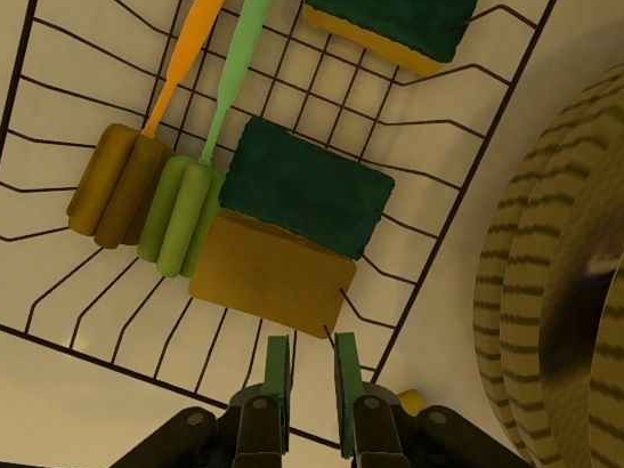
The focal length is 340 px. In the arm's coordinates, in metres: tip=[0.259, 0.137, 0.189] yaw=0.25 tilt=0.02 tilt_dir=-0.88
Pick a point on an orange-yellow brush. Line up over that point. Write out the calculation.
Orange-yellow brush: at (134, 159)
Where the gripper would land: (305, 280)
Error right in the picture ~ -0.113 m
Error up in the picture ~ 0.088 m
Picture right, in the arm's axes = (cos(yaw), sin(yaw)) = (cos(0.25), sin(0.25)) = (0.969, 0.247)
Picture up, in the arm's axes = (-sin(yaw), cos(yaw)) = (-0.247, 0.969)
Move = error right * picture right + error up * picture up = -0.113 * (0.969, 0.247) + 0.088 * (-0.247, 0.969) = (-0.131, 0.057) m
New position = tip + move = (0.259, 0.137) + (-0.131, 0.057) = (0.128, 0.194) m
Distance to move = sqrt((-0.131)**2 + 0.057**2) = 0.143 m
Lined up before the move (within 0.02 m)? 0.143 >= 0.02, so no
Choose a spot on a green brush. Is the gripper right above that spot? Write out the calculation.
Green brush: at (184, 204)
Where the gripper would land: (305, 280)
Error right in the picture ~ -0.080 m
Error up in the picture ~ 0.058 m
Picture right, in the arm's axes = (cos(yaw), sin(yaw)) = (cos(0.25), sin(0.25)) = (0.969, 0.247)
Picture up, in the arm's axes = (-sin(yaw), cos(yaw)) = (-0.247, 0.969)
Move = error right * picture right + error up * picture up = -0.080 * (0.969, 0.247) + 0.058 * (-0.247, 0.969) = (-0.092, 0.036) m
New position = tip + move = (0.259, 0.137) + (-0.092, 0.036) = (0.167, 0.173) m
Distance to move = sqrt((-0.092)**2 + 0.036**2) = 0.099 m
Lined up (within 0.02 m)? 0.099 >= 0.02, so no
